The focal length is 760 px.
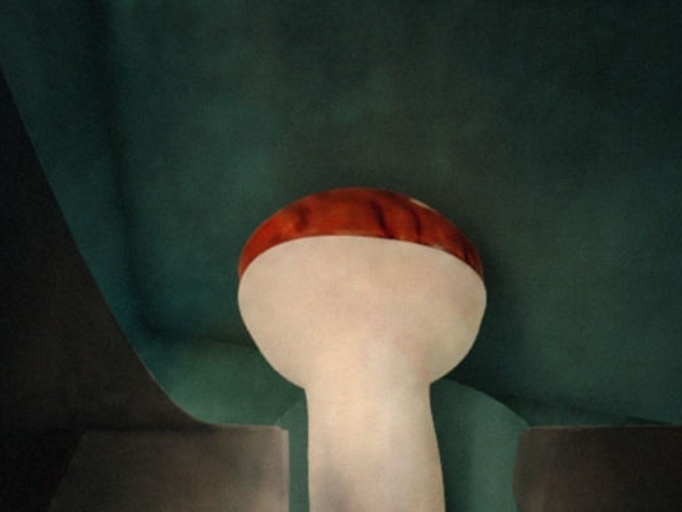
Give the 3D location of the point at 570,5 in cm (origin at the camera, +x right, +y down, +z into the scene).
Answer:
(4.0, -4.3, 13.3)

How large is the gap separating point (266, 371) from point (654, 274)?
91 millimetres

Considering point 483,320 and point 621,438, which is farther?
point 483,320

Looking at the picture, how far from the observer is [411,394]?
0.128 metres

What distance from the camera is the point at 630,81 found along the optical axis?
137 mm

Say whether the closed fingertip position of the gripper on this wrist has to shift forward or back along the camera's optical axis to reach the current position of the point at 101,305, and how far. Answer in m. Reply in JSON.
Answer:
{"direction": "back", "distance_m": 0.084}

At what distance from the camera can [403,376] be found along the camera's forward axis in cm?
13.0

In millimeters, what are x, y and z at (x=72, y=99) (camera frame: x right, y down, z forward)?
(-55, -32, 154)

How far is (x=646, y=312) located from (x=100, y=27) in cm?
12.9

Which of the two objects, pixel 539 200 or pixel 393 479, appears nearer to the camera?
pixel 393 479

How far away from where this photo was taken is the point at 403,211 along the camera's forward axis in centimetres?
13.6

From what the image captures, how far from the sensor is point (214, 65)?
15.6 cm

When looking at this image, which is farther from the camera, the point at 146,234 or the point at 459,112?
the point at 146,234

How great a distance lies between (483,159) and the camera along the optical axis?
0.152m

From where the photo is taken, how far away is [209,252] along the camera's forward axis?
182 millimetres

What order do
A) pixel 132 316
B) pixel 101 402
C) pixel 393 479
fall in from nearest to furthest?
1. pixel 101 402
2. pixel 393 479
3. pixel 132 316

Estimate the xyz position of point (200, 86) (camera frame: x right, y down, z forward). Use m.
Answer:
(-0.030, -0.036, 0.159)

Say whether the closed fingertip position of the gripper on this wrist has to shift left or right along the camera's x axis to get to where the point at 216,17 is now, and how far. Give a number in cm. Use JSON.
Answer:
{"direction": "left", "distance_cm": 3.4}

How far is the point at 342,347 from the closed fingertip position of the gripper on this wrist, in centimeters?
2.4

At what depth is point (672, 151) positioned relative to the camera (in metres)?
0.142

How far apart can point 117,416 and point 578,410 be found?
161 millimetres

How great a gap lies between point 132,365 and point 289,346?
104 mm

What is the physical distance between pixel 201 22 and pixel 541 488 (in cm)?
10.7

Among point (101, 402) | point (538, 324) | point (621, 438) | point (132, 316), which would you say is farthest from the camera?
point (132, 316)

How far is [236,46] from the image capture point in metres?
0.153

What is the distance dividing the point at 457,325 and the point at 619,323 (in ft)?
0.153

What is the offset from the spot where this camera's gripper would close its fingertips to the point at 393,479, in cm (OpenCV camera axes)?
(-0.1, 0.4, 0.2)
